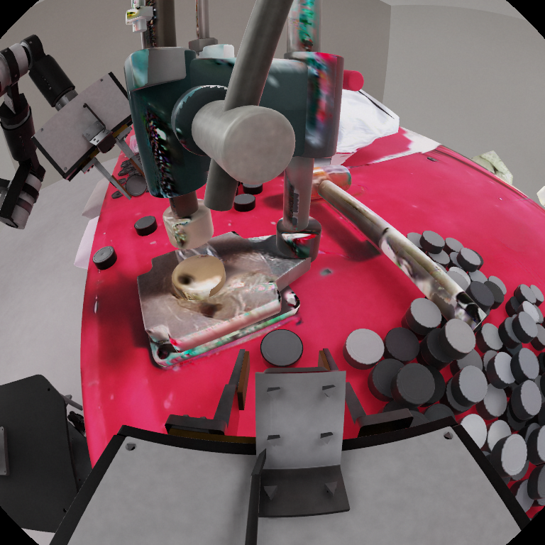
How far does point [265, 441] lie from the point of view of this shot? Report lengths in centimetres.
6.3 centimetres
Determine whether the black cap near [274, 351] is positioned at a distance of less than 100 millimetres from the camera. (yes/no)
no
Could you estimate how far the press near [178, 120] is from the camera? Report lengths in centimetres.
9.6 centimetres
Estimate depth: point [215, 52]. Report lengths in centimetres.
10.0 centimetres
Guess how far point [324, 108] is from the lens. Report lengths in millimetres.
145 millimetres
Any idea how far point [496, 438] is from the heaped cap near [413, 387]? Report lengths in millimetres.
108 millimetres
